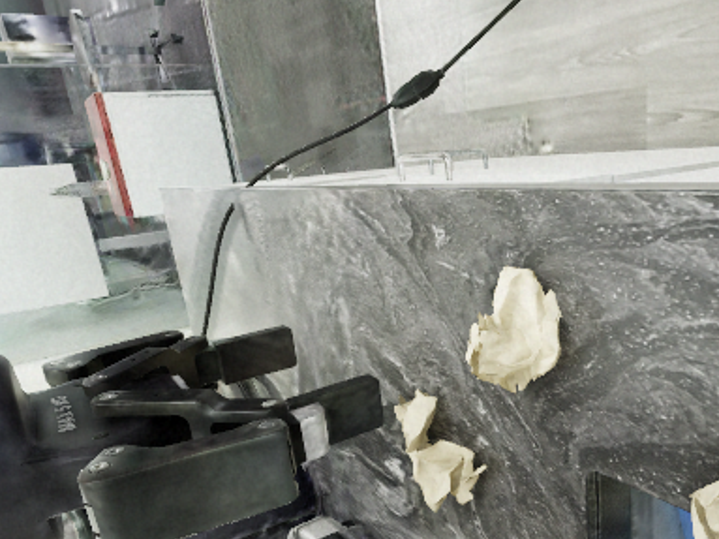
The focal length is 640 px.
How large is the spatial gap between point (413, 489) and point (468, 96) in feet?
4.545

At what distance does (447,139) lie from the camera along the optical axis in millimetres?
1919

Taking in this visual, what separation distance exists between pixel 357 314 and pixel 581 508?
1.037 ft

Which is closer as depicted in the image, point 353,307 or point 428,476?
point 428,476

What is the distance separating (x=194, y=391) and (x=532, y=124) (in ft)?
4.889

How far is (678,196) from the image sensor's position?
299mm

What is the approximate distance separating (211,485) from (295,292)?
0.591 meters

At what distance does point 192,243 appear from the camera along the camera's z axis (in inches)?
45.78

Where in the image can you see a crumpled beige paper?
[494, 352]

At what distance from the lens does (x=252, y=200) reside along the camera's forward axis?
0.853 metres

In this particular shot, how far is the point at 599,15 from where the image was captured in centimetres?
135.6

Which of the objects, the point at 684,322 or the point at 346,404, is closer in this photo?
the point at 346,404

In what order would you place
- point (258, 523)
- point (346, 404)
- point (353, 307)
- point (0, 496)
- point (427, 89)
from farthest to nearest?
point (427, 89)
point (258, 523)
point (353, 307)
point (346, 404)
point (0, 496)

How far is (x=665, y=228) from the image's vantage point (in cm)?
30.9

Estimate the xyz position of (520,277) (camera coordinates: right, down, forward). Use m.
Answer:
(0.103, 0.005, 0.398)

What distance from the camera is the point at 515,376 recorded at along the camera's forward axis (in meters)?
0.429

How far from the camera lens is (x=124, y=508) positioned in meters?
0.195

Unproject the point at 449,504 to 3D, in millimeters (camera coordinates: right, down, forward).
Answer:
(82, 216, 562)
